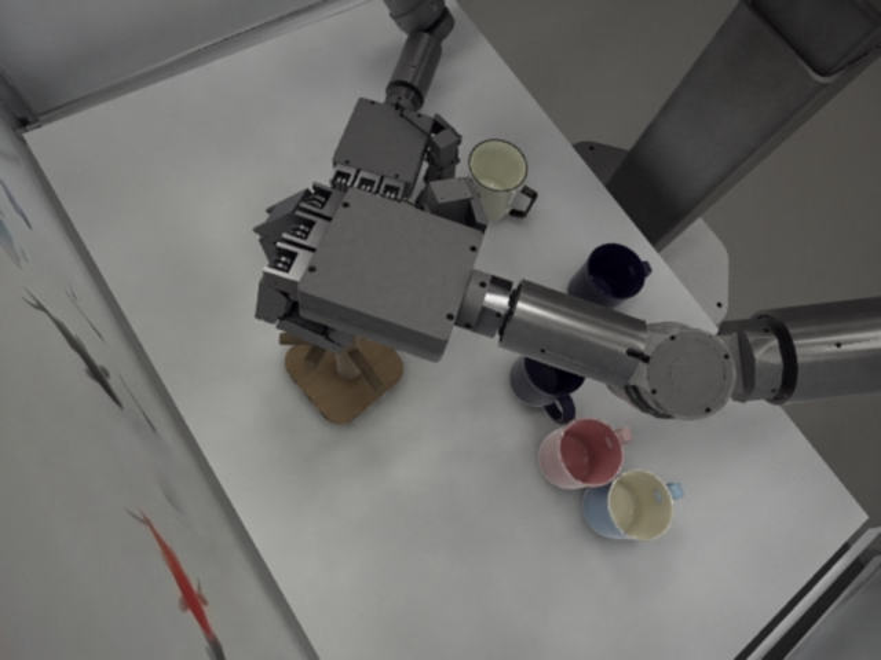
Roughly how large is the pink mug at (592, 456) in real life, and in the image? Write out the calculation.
Actual size ≈ 10.0 cm
Opposite edges: (542, 444), (622, 464)
Size in pixels = √((622 - 542)² + (464 - 444)²) = 82 px
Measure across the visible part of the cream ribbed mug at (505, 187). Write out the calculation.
Actual size ≈ 12.4 cm
Opposite edges: (482, 141), (521, 218)
Size in pixels = √((521 - 482)² + (218 - 141)²) = 86 px
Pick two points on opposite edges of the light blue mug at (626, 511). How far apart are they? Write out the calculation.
Actual size ≈ 8.8 cm
Opposite edges: (617, 538), (643, 470)
Size in pixels = √((643 - 617)² + (538 - 470)²) = 73 px
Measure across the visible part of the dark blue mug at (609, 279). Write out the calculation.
Actual size ≈ 7.8 cm
Opposite edges: (585, 261), (632, 296)
Size in pixels = √((632 - 585)² + (296 - 261)²) = 59 px
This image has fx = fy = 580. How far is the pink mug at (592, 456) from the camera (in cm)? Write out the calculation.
Distance = focal length · actual size / size in pixels = 580 · 10.0 / 82 = 70.7 cm
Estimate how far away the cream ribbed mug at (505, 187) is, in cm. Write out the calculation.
Distance = focal length · actual size / size in pixels = 580 · 12.4 / 86 = 83.6 cm
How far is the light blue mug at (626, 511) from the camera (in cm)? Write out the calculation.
Distance = focal length · actual size / size in pixels = 580 · 8.8 / 73 = 69.9 cm
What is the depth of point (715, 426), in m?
0.817
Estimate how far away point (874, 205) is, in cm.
193.8
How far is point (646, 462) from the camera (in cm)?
78.8
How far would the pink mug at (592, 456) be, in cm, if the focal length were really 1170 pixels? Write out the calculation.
Distance = focal length · actual size / size in pixels = 1170 · 10.0 / 82 = 142.7 cm
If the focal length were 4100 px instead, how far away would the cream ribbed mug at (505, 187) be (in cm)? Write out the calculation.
Distance = focal length · actual size / size in pixels = 4100 · 12.4 / 86 = 591.2 cm
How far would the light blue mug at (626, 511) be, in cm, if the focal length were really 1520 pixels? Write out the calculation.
Distance = focal length · actual size / size in pixels = 1520 · 8.8 / 73 = 183.2 cm
